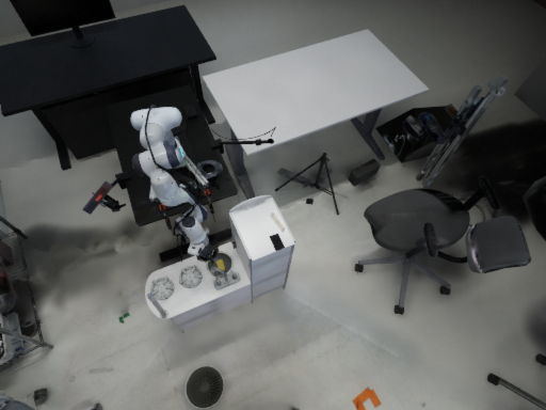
how far away is the grey office chair at pixel <422, 220> from the camera in this shot
(Unit: feet) No need to be exact.
Close to 7 ft.
Guess how far the point at <506, 232> is from the lens. (Unit: feet) No need to be exact.
Looks like 6 ft.
What distance is the point at <98, 62> from the camera at, in feet? No need to be exact.
That's 9 ft.
distance from the point at <506, 232> to the grey office chair at pixel <422, 220>, in feet? No need to be exact.
It's about 2 ft.
What depth does the camera see the point at <287, 114> at, in feet? No need to be exact.
Its depth is about 8 ft.
